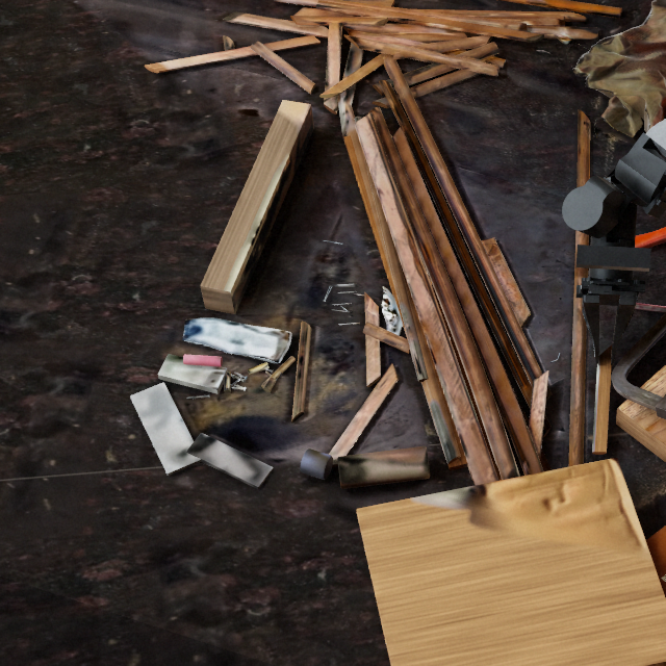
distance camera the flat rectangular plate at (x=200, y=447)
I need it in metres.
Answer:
2.24
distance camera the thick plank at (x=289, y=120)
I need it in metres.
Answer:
2.53
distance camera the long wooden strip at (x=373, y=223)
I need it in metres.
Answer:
2.45
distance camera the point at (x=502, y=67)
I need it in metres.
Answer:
2.63
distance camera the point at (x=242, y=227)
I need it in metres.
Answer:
2.41
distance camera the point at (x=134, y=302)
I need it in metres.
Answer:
2.41
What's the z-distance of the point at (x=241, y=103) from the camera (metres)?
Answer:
2.63
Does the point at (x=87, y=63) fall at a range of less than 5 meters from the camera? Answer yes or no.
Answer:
yes
